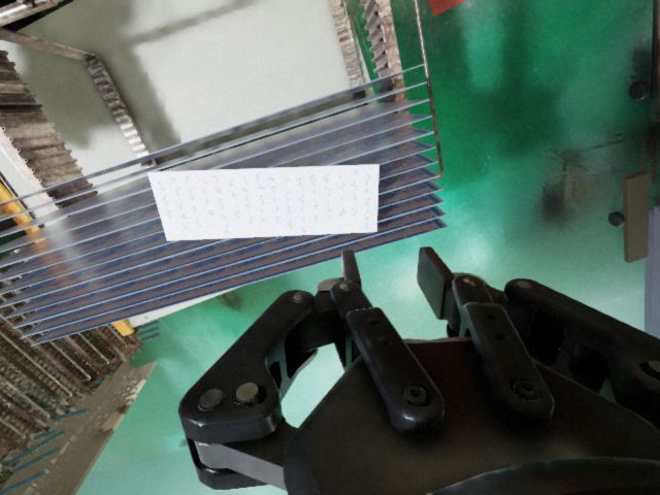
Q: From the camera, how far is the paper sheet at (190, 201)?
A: about 0.304 m
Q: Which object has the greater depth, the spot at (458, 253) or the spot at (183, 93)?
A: the spot at (458, 253)
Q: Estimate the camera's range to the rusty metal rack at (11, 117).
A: about 0.428 m
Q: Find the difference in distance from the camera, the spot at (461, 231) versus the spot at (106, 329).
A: about 0.679 m
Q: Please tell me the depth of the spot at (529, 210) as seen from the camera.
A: about 1.585 m
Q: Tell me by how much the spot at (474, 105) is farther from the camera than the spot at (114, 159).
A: about 0.713 m
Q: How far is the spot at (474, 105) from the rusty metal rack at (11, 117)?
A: about 1.492 m
